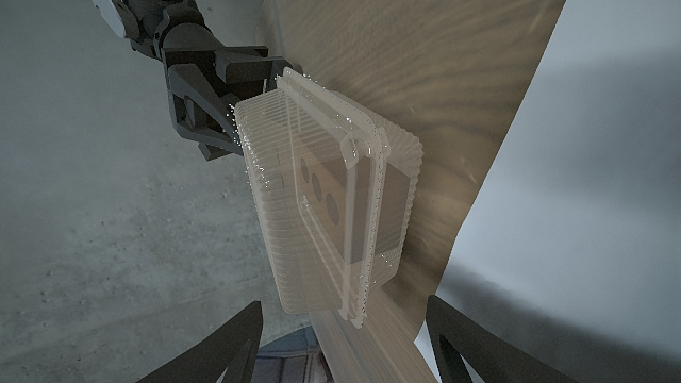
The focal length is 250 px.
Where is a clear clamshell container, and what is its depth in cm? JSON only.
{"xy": [317, 225], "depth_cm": 11.3}
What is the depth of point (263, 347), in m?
0.631
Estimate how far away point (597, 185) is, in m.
0.063
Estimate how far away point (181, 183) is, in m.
0.528
